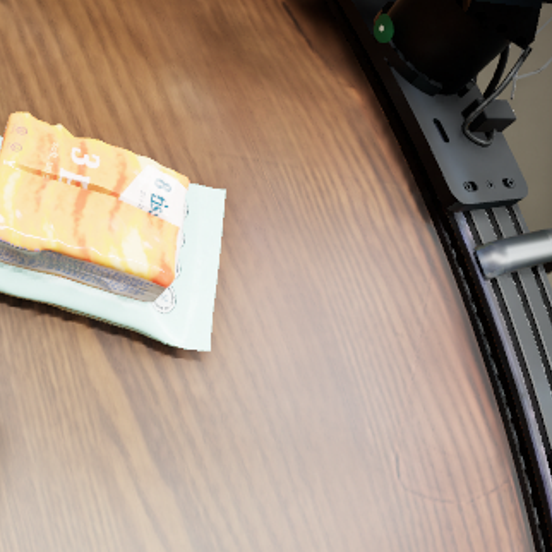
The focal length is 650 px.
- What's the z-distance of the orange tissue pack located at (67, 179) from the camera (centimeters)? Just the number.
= 22.1
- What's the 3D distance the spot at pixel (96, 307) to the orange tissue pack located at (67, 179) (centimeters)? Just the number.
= 5.1
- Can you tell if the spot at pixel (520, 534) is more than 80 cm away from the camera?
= No.
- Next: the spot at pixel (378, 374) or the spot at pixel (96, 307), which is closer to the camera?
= spot at pixel (96, 307)
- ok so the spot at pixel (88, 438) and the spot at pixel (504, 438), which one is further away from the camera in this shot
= spot at pixel (504, 438)
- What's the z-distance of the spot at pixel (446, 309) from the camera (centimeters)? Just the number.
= 34.4
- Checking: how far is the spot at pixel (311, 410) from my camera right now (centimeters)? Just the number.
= 28.5
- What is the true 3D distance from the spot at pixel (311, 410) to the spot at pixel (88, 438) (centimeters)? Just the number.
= 10.1
